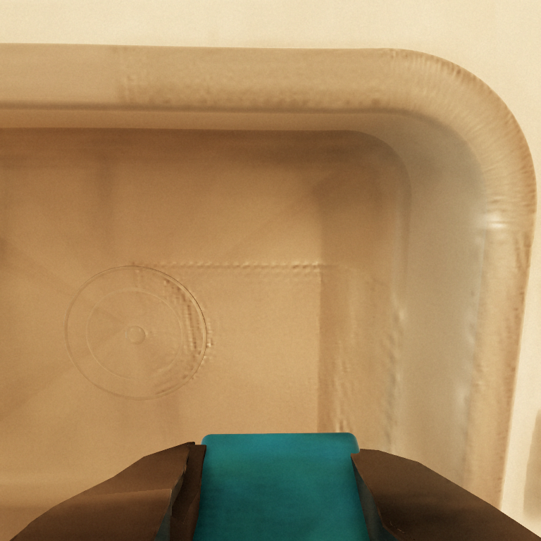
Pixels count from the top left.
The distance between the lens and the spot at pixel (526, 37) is 118 mm.
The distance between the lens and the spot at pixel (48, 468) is 215 mm.
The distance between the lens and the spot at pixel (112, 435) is 212 mm.
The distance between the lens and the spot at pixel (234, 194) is 190 mm.
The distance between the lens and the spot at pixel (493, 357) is 131 mm.
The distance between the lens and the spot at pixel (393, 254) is 193 mm.
